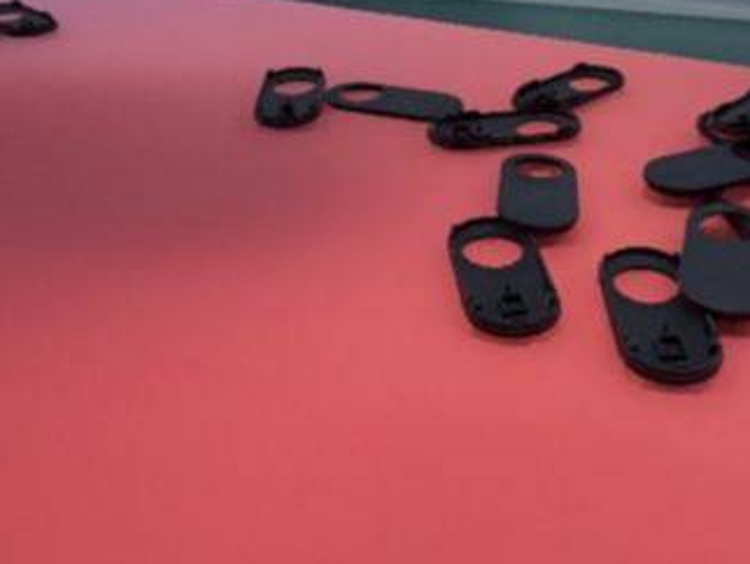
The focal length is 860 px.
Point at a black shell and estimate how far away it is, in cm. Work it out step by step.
Pixel: (529, 208)
Endpoints: (498, 194), (577, 194)
Size in the image = 577 - 498 = 79 px
Physical size ~ 1.4 cm
Distance from the camera = focal length * physical size / size in the image = 860 * 1.4 / 79 = 15.2 cm
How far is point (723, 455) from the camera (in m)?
0.103
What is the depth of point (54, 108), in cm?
19.1
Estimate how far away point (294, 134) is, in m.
0.180
